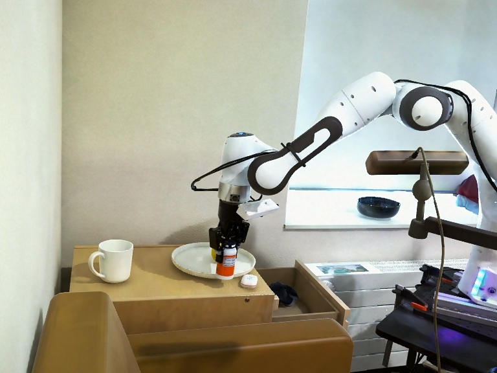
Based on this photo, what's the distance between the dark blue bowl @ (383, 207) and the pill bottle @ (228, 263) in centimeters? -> They're about 93 cm apart.
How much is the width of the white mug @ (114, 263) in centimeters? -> Looks like 12 cm.
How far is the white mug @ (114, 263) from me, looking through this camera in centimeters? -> The camera is 127 cm from the white mug @ (114, 263).
